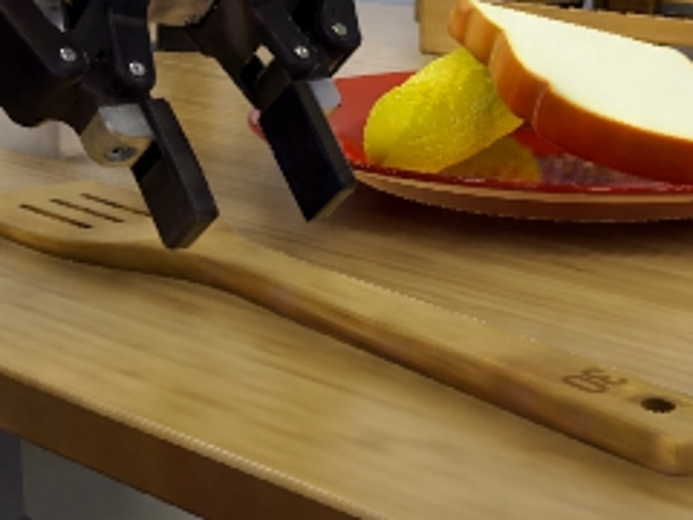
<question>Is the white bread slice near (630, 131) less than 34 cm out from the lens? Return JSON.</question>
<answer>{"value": false}</answer>
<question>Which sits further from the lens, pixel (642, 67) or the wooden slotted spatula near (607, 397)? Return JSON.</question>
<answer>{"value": "pixel (642, 67)"}</answer>
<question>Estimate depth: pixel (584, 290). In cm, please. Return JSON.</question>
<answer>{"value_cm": 40.5}</answer>
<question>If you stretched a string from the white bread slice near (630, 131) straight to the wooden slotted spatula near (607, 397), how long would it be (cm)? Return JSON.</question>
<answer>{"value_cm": 19.8}</answer>
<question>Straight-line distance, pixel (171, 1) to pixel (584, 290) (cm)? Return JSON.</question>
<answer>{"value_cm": 14.9}</answer>
